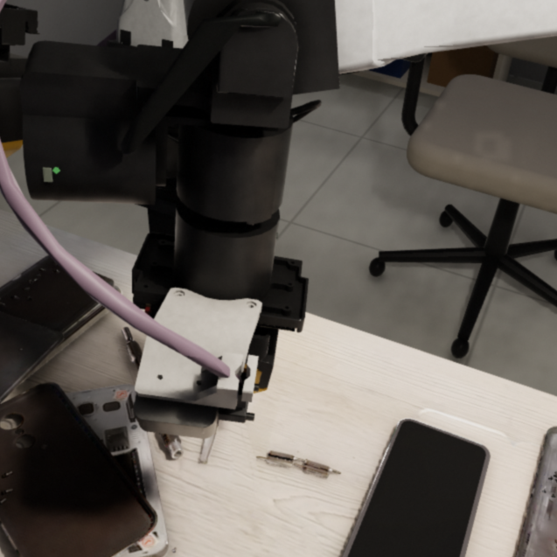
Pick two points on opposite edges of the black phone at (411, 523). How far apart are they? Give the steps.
Physical size ≈ 7.1 cm
Edges: (363, 504), (467, 546)
Apparent size = √((467 − 363)² + (546 − 504)²) = 112 px
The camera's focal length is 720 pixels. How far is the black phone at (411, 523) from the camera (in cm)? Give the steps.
Depth = focal length × physical size ÷ apparent size = 720 × 7.1 ÷ 112 = 45.6 cm
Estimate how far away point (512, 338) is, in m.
1.77
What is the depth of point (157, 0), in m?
0.60
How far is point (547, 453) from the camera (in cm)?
52.7
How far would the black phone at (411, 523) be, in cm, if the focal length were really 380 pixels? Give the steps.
Depth = focal length × physical size ÷ apparent size = 380 × 7.1 ÷ 112 = 24.1 cm
